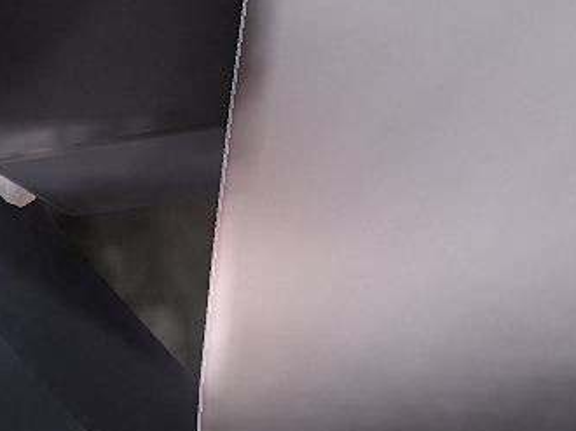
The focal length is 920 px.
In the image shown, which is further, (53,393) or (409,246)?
(53,393)

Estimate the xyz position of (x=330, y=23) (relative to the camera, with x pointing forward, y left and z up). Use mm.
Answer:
(133, -6, 28)

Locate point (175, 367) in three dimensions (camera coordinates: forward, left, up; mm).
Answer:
(219, 26, -35)

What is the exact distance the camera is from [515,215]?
13.2cm

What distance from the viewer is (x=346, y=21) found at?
133 millimetres

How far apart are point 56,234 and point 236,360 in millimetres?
100

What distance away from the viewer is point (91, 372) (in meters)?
0.18

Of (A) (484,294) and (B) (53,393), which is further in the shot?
(B) (53,393)

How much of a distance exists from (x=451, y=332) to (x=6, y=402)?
3.21 inches

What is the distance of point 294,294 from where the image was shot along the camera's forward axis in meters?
0.14

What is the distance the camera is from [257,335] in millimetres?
136

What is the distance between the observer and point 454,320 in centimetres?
13.4

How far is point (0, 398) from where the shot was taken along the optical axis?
16.7 centimetres

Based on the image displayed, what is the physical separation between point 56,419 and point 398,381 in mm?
66

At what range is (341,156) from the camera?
0.439 feet

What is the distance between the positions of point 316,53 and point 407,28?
0.044ft

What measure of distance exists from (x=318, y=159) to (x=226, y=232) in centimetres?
1.7

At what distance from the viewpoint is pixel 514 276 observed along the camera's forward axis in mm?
133

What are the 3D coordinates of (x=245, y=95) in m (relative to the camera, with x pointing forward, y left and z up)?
(0.134, 0.006, 0.017)

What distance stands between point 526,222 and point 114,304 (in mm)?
116
